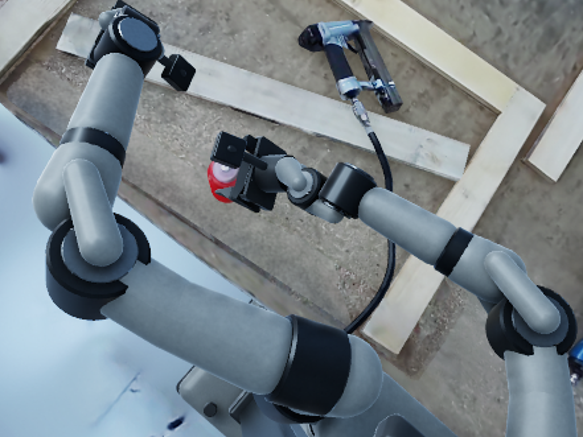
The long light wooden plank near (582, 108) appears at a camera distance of 44.0 inches.
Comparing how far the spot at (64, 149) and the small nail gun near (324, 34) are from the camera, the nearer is the spot at (64, 149).
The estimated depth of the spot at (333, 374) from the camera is 18.9 inches.
